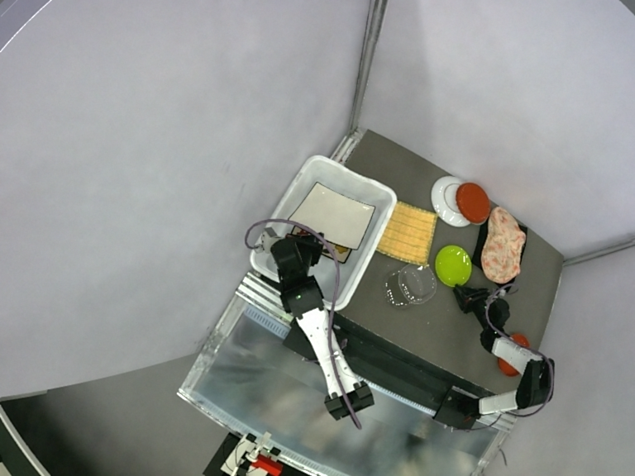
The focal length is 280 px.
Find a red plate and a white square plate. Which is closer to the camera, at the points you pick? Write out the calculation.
Red plate: pixel (473, 200), depth: about 96.9 cm
White square plate: pixel (346, 228), depth: about 82.8 cm
Compare the depths: 82.8 < 96.9
Answer: white square plate
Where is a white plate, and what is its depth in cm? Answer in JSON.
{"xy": [451, 216], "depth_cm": 98.4}
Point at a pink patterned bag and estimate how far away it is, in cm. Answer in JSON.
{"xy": [508, 249], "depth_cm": 93.4}
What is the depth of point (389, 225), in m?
0.985
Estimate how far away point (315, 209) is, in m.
0.857
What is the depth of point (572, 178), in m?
0.643
